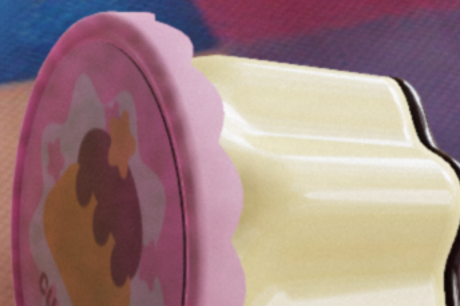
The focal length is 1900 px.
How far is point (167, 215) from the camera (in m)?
0.212
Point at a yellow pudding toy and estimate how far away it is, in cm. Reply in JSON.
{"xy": [197, 238], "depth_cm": 20.6}
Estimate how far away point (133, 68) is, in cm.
22.0
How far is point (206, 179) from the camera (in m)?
0.207
